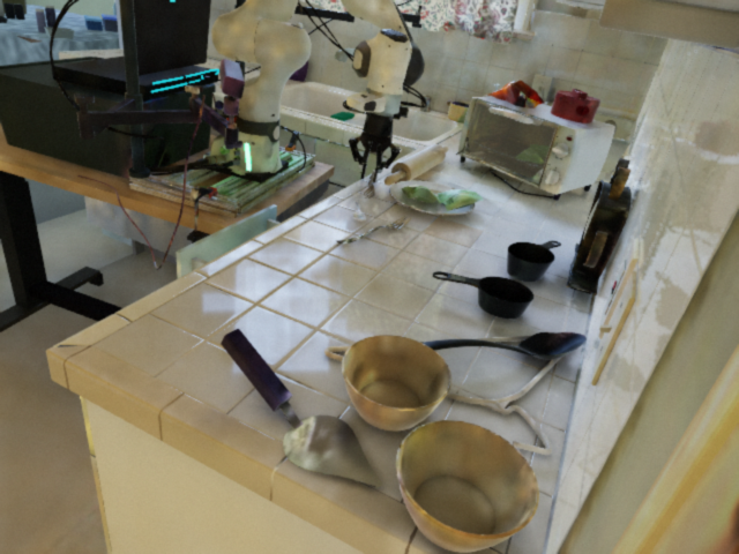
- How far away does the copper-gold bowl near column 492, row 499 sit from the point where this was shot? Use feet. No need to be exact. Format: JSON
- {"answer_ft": 2}
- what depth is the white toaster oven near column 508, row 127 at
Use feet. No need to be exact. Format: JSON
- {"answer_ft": 5}
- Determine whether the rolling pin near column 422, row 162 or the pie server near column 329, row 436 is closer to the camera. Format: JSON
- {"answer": "pie server"}
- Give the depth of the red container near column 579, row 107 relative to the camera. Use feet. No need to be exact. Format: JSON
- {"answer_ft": 5}
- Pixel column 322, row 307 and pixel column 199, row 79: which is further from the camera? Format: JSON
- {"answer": "pixel column 199, row 79"}
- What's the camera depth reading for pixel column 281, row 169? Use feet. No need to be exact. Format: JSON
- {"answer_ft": 5}
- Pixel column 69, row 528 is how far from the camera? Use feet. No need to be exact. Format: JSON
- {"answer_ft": 5}
